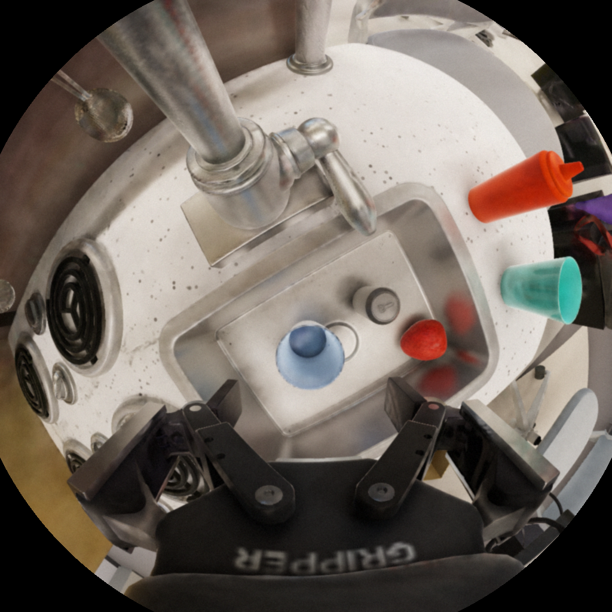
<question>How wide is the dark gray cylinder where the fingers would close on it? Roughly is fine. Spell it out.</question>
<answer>Three centimetres</answer>
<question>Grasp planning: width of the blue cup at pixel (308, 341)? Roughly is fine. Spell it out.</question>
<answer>Five centimetres</answer>
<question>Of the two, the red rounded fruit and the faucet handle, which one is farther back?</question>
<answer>The red rounded fruit</answer>
